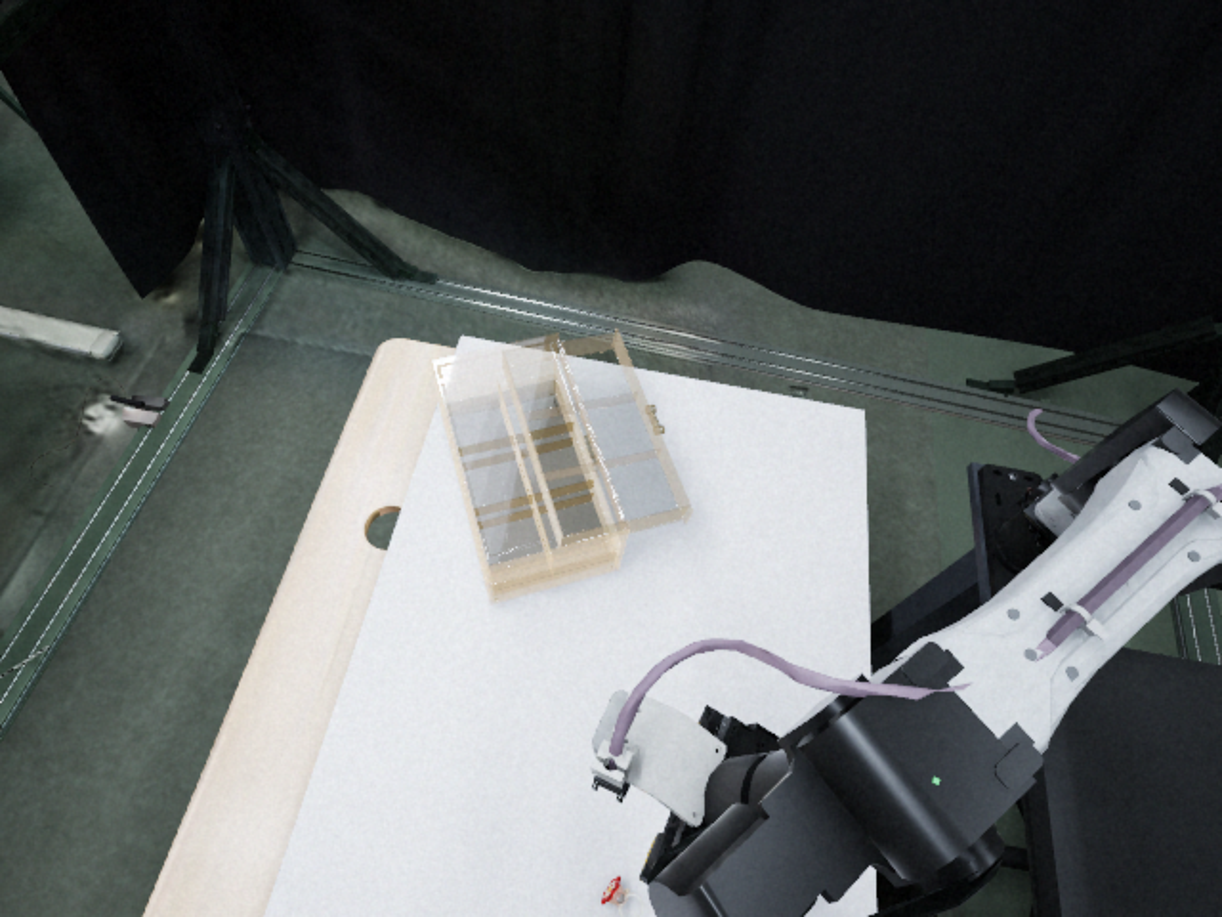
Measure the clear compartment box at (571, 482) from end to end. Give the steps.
True size ≈ 24.9 cm
Endpoints: (534, 338), (596, 576)
Apparent size = √((596 - 534)² + (576 - 338)²) = 246 px
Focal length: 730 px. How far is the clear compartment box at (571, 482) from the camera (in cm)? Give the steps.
Depth = focal length · true size / apparent size = 730 · 24.9 / 246 = 73.9 cm
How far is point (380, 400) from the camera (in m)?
0.845
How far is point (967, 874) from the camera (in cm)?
30.2
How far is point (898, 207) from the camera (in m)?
1.508
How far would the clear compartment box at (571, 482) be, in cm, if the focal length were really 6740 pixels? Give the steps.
Depth = focal length · true size / apparent size = 6740 · 24.9 / 246 = 682.2 cm
